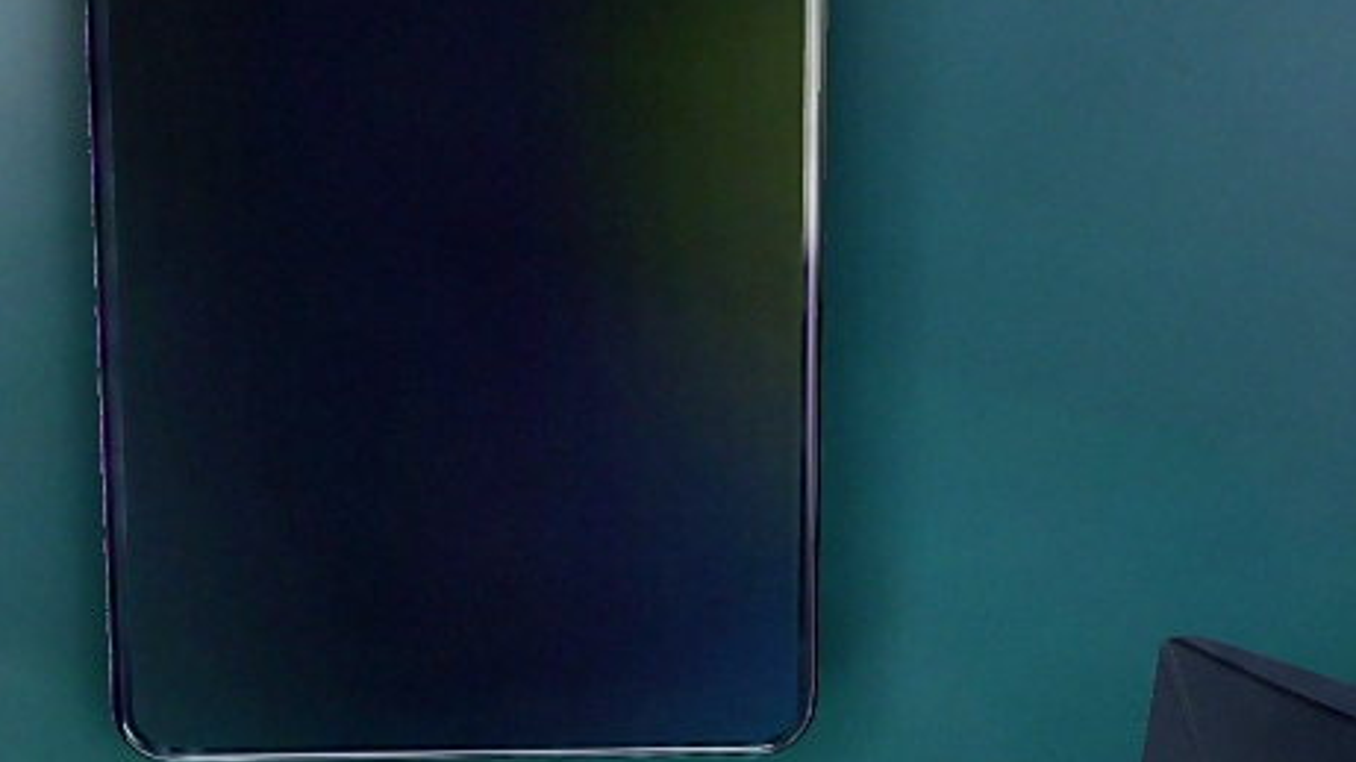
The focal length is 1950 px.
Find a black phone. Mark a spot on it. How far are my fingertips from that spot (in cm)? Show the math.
Where the fingertips would meet: pixel (479, 745), depth: about 13.0 cm
Black phone: pixel (572, 401), depth: about 18.9 cm
Ahead = object depth - fingertip depth = 18.9 - 13.0 = 5.9 cm
Right of the fingertips: about 1.1 cm
Down from the fingertips: about -1.9 cm
Total distance = sqrt(ahead^2 + right^2 + down^2) = sqrt(5.9^2 + 1.1^2 + (-1.9)^2) = 6.3 cm
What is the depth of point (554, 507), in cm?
19.0
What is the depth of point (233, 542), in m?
0.19
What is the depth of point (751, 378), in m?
0.19
